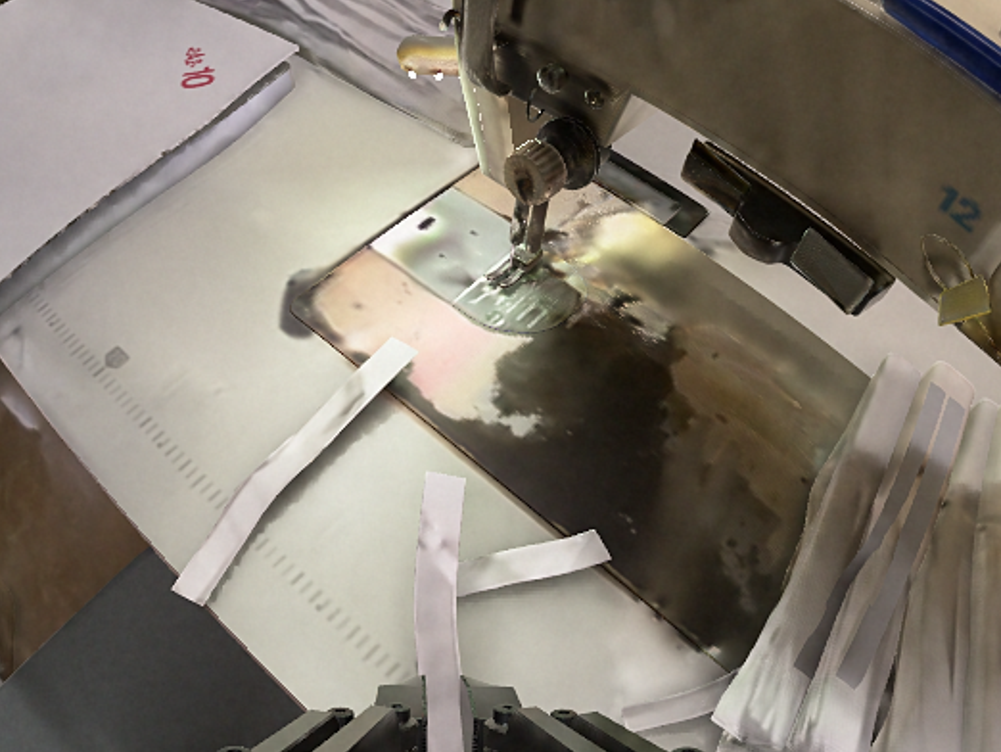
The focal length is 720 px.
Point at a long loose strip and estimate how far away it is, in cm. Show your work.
Position in the image: (300, 455)
Edge pixels: (179, 594), (397, 339)
Size in pixels = √((397 − 179)² + (594 − 339)²) = 335 px
Actual size ≈ 13.9 cm
Distance = focal length × actual size / size in pixels = 720 × 13.9 / 335 = 29.9 cm
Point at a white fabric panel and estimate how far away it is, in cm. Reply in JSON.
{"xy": [25, 102], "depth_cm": 38.3}
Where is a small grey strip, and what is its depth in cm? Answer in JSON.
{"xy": [925, 505], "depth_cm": 24.1}
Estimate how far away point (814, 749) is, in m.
0.20
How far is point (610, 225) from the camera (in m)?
0.36
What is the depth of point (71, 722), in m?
0.68
